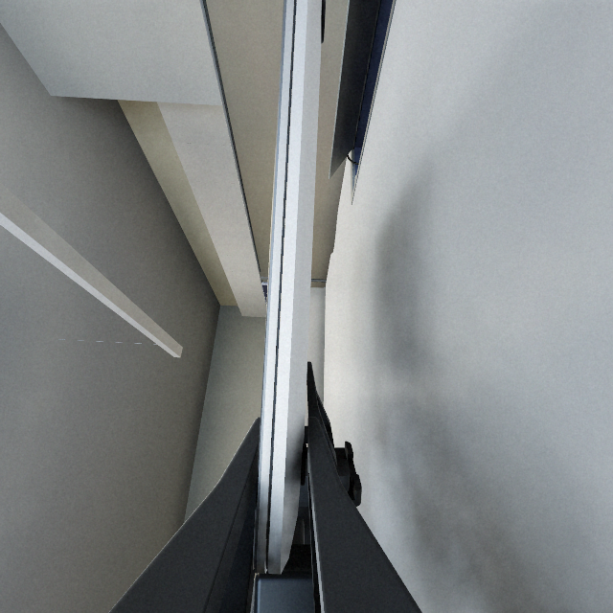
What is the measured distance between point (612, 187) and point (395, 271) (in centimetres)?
20.5

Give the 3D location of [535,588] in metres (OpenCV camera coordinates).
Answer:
(0.074, 0.091, 0.105)

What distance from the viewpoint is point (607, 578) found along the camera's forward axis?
0.081m

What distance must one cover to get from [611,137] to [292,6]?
0.100m

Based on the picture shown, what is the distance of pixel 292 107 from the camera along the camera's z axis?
9.8cm

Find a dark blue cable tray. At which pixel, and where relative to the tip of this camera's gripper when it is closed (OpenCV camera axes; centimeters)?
(371, 83), offset (11.4, -41.2, 41.3)

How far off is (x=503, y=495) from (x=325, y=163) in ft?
2.598

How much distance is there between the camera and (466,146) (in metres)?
0.166

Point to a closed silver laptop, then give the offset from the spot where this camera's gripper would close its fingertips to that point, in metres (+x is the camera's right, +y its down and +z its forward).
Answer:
[301, 94], offset (0.006, -0.110, -0.022)

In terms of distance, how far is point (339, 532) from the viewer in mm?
70

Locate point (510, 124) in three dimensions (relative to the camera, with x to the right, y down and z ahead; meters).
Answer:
(0.082, -0.073, 0.130)

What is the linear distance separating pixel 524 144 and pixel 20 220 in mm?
1511

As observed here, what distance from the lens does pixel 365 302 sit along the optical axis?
427mm

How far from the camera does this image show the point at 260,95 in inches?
25.43

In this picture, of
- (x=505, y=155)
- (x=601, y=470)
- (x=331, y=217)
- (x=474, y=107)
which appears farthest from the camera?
(x=331, y=217)

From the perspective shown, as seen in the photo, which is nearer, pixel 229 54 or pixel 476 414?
pixel 476 414

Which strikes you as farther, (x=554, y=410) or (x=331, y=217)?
(x=331, y=217)

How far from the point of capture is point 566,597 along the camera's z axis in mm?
93

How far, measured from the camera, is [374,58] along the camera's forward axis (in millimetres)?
500
